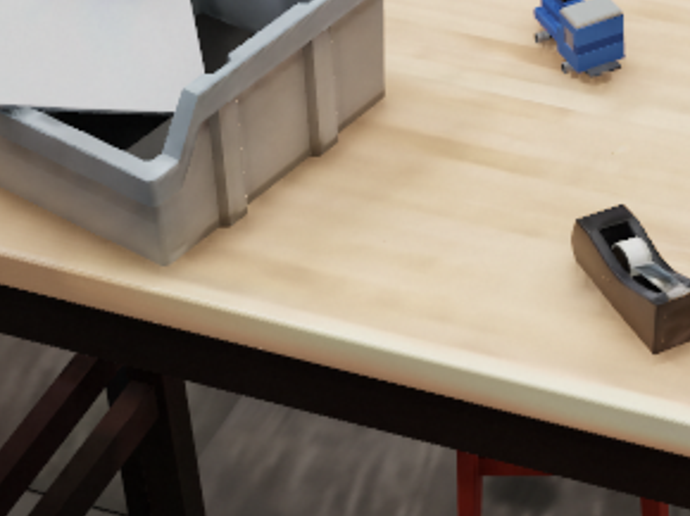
camera depth of the point at [379, 229]:
258 centimetres
the point at [676, 452] z distance from camera:
239 centimetres
Euclidean the point at [320, 110]–the point at [410, 8]:
25 centimetres
